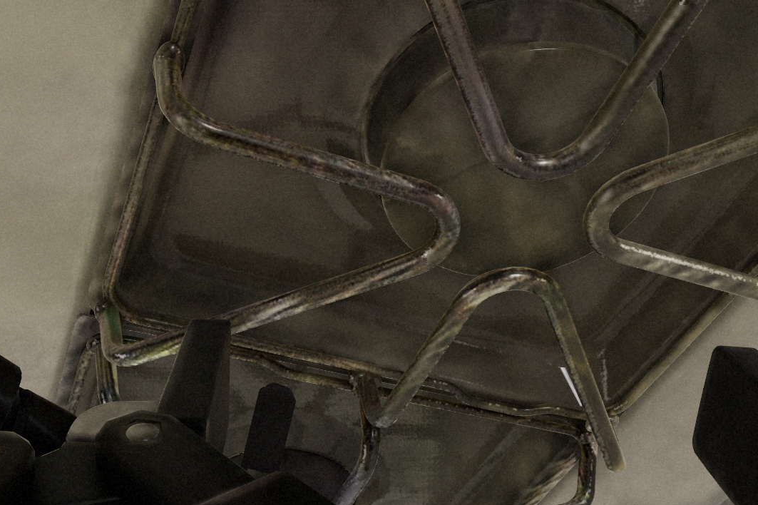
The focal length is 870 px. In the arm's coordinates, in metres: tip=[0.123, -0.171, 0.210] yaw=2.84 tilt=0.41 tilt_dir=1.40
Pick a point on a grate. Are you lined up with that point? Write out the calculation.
Grate: at (587, 451)
Going straight down, the gripper lands at: (388, 40)
Offset right in the image ~ 0.101 m
Offset up in the image ~ -0.173 m
Image right, in the arm's axes = (cos(yaw), sin(yaw)) = (cos(2.84), sin(2.84)) = (-0.955, 0.297)
Image up, in the arm's axes = (-sin(yaw), cos(yaw)) = (-0.297, -0.955)
Move = offset right * image right + offset up * image up = 0.101 * (-0.955, 0.297) + (-0.173) * (-0.297, -0.955) = (-0.045, 0.195) m
New position = tip + move = (0.123, -0.171) + (-0.045, 0.195) = (0.078, 0.024) m
Length of the move = sqrt((-0.045)**2 + 0.195**2) = 0.200 m
Lined up (within 0.02 m)? 0.200 >= 0.02, so no
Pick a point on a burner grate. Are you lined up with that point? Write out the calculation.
Burner grate: at (606, 440)
Going straight down, the gripper lands at: (388, 40)
Offset right in the image ~ 0.089 m
Offset up in the image ~ -0.131 m
Image right, in the arm's axes = (cos(yaw), sin(yaw)) = (cos(2.84), sin(2.84)) = (-0.955, 0.297)
Image up, in the arm's axes = (-sin(yaw), cos(yaw)) = (-0.297, -0.955)
Move = offset right * image right + offset up * image up = 0.089 * (-0.955, 0.297) + (-0.131) * (-0.297, -0.955) = (-0.046, 0.152) m
New position = tip + move = (0.123, -0.171) + (-0.046, 0.152) = (0.077, -0.019) m
Length of the move = sqrt((-0.046)**2 + 0.152**2) = 0.159 m
Lined up (within 0.02 m)? 0.159 >= 0.02, so no
